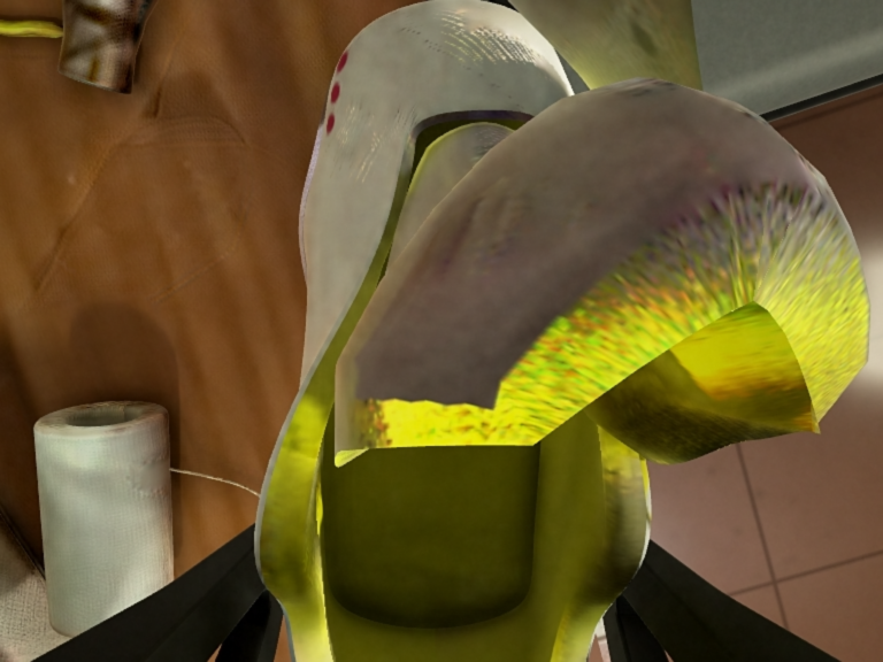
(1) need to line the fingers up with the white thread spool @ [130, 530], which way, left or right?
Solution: Pretty sure it's left.
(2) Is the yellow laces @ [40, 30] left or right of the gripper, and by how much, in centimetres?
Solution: Roughly 14.8 cm to the left for the yellow laces @ [40, 30].
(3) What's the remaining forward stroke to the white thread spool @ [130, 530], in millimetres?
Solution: Roughly 66 mm ahead of the tips.
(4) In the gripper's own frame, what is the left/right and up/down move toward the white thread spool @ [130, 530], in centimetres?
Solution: To center the white thread spool @ [130, 530] on the tool axis, the gripper moves 11.1 cm to the left and 5.9 cm down.
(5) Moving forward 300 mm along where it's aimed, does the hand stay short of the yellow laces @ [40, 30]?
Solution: No.
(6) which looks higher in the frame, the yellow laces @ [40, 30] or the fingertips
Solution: The yellow laces @ [40, 30] is higher in the frame.
